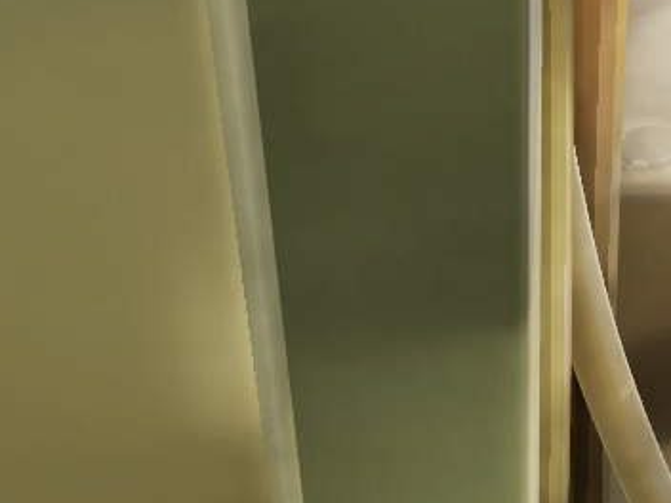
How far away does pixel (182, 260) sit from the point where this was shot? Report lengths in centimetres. 40.2 cm
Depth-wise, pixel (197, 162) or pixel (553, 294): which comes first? Pixel (197, 162)
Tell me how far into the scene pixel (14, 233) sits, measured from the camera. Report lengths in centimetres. 40.0 cm
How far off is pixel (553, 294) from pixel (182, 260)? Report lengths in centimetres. 20.0 cm
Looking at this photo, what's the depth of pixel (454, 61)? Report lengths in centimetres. 39.9 cm
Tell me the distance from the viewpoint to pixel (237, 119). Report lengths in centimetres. 38.3 cm
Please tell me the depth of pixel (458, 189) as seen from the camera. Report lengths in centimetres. 42.2 cm
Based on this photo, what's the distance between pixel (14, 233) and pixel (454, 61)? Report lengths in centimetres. 7.5 cm
